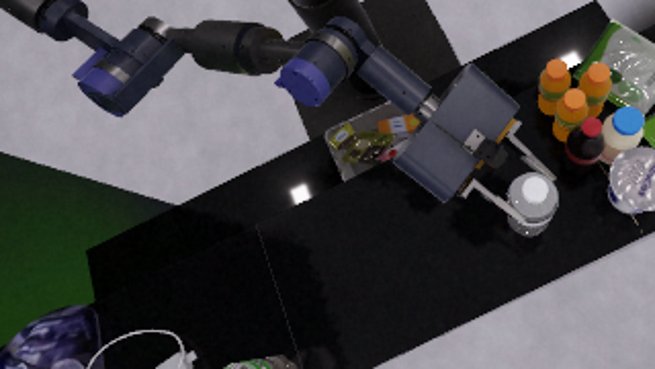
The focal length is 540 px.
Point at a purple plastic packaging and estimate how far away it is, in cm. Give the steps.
Position in the image: (72, 339)
Edge pixels: (14, 353), (91, 326)
Size in the image = sqrt((91 - 14)^2 + (353 - 326)^2) = 82 px
True size: about 14.4 cm
Distance from the camera = focal length * true size / size in the image = 540 * 14.4 / 82 = 94.8 cm
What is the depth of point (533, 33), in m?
1.460
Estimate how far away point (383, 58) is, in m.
0.656
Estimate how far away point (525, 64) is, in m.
1.437
